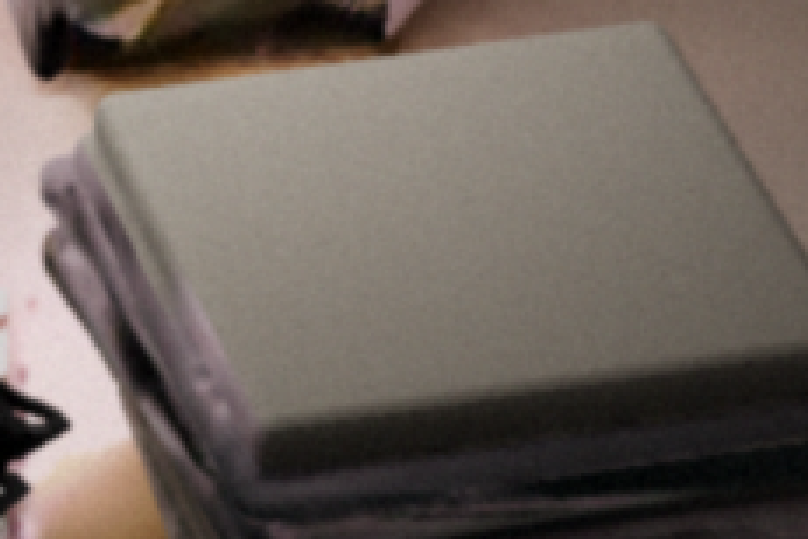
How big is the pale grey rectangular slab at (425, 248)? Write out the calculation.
Physical span ≈ 37.0 cm
Endpoints: (168, 286), (772, 198)
Apparent span = √((772 − 168)² + (286 − 198)²) = 610 px
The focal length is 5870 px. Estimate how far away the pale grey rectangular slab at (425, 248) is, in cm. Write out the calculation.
Distance = focal length × physical span ÷ apparent span = 5870 × 37.0 ÷ 610 = 356.0 cm
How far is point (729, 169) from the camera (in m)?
3.52
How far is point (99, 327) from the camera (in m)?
3.57
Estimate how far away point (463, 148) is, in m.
3.53
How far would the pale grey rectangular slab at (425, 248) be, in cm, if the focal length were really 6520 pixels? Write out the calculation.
Distance = focal length × physical span ÷ apparent span = 6520 × 37.0 ÷ 610 = 395.5 cm
